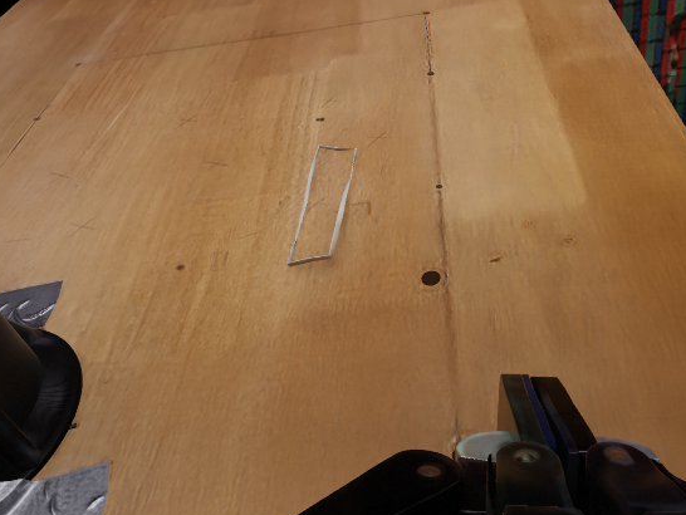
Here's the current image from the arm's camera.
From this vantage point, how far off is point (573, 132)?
Approximately 371 mm.
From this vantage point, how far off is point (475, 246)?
Approximately 321 mm.
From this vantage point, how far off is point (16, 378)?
Approximately 284 mm.
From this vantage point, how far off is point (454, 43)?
Approximately 475 mm.
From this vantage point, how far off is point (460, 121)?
Approximately 401 mm.
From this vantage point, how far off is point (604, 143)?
Approximately 358 mm.
